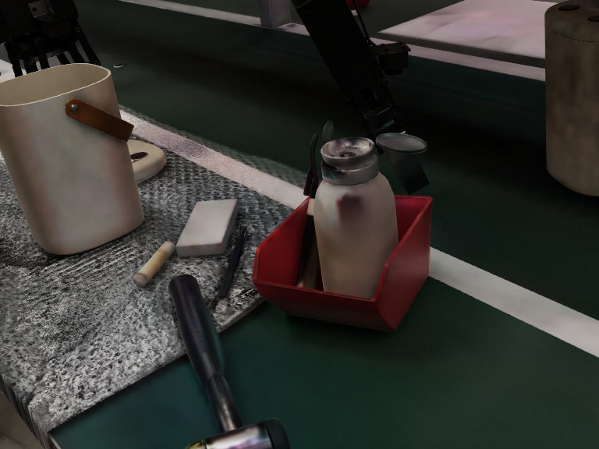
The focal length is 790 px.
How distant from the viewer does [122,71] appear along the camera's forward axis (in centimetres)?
139.8

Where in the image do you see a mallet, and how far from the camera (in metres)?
[248, 436], 0.471 metres

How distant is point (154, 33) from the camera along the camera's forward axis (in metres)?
1.626

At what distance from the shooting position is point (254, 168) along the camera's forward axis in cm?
89.3

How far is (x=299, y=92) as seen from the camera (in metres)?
1.164

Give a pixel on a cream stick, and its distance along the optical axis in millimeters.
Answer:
(166,249), 721 millimeters

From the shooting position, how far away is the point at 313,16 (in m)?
0.660

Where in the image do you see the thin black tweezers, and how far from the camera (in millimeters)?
[228,275], 680 millimeters

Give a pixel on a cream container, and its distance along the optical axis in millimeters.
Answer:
(75, 196), 731 millimeters

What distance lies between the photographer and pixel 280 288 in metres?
0.588

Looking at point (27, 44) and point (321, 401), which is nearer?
point (321, 401)

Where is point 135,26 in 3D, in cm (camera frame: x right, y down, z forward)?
(-35.7, -43.1, 170.8)

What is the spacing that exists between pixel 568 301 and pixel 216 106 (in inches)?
26.57

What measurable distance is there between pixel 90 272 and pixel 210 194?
0.171 metres

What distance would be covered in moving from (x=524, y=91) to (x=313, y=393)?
62.9 cm

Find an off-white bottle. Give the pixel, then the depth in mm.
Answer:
(355, 167), 558 mm

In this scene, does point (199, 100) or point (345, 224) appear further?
point (199, 100)

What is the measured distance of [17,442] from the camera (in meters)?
1.647

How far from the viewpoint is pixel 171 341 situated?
61.2 cm

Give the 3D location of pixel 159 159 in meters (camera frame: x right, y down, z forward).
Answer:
(-0.162, -0.076, 0.911)

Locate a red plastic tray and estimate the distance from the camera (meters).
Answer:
[279, 253], 0.628 meters

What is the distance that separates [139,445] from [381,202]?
237 millimetres

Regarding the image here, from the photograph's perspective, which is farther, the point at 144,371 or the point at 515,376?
the point at 144,371
